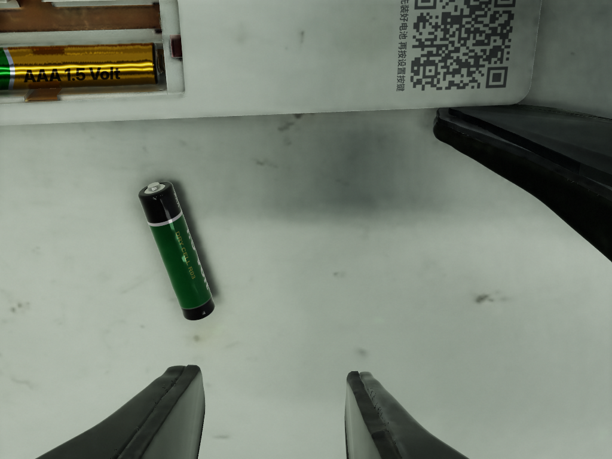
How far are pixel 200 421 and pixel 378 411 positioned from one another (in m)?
0.05

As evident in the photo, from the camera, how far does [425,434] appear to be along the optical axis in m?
0.10

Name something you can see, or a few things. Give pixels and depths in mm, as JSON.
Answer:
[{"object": "green battery", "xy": [162, 230], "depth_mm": 198}]

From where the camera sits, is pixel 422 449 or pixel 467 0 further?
pixel 467 0

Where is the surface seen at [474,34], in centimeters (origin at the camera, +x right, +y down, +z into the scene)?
(4.1, -4.8, 17.3)

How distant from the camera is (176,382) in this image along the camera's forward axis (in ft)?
0.43

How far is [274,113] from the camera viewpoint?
17.6 cm

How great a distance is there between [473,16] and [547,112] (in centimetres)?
3.5

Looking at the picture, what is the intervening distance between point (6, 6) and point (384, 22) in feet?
0.30

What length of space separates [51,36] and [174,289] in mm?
79

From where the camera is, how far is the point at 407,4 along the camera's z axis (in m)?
0.17

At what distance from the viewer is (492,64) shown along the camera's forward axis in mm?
177

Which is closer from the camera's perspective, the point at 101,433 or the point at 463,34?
the point at 101,433

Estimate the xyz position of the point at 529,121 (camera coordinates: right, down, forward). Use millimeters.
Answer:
(56, -27, 176)

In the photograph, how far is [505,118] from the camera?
0.18m

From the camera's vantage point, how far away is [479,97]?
18.0cm

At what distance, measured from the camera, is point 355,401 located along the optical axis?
0.413 feet
